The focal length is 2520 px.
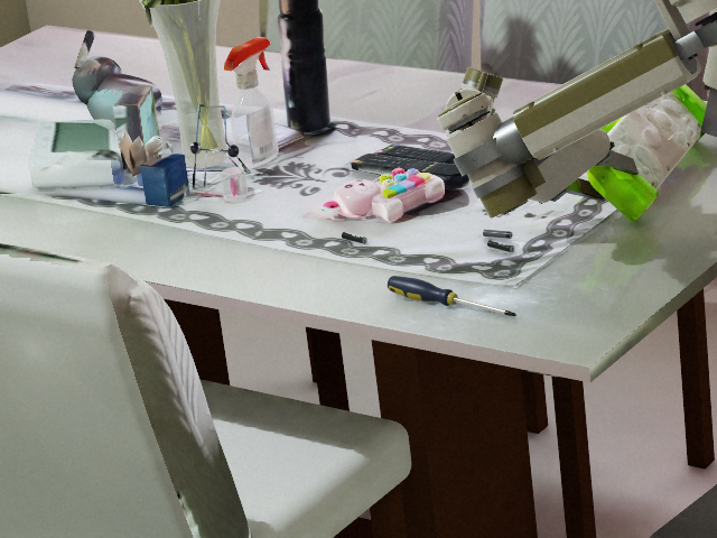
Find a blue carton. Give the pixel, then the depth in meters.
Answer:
(142, 158), 3.879 meters

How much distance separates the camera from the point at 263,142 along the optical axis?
3.968m

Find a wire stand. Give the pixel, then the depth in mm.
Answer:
(234, 151), 3891 mm

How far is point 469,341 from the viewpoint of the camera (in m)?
3.310

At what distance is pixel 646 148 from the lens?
3.669 metres

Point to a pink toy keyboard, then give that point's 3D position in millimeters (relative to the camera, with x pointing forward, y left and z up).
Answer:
(352, 203), at (3718, 9, 97)

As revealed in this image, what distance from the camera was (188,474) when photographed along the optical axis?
3.298 m

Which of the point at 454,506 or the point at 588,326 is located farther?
the point at 454,506

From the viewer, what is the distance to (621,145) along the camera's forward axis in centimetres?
363.0

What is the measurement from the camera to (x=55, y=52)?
463.8cm

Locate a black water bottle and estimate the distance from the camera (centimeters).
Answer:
(309, 107), 407.0 centimeters

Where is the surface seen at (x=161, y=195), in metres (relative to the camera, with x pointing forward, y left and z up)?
(3.856, 0.301, 0.112)

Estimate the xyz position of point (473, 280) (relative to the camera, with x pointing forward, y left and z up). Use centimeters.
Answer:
(348.3, -15.9, -1.6)

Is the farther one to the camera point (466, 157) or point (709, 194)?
point (709, 194)

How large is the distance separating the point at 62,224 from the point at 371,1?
95.6cm

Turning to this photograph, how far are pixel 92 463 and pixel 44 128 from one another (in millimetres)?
833

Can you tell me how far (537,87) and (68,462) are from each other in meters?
1.181

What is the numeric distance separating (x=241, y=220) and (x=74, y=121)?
15.85 inches

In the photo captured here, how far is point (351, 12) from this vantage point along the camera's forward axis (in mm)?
4596

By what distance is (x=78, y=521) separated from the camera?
345.6 cm

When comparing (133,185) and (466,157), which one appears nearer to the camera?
(466,157)

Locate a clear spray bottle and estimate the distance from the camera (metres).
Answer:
[250, 124], 3.942 metres
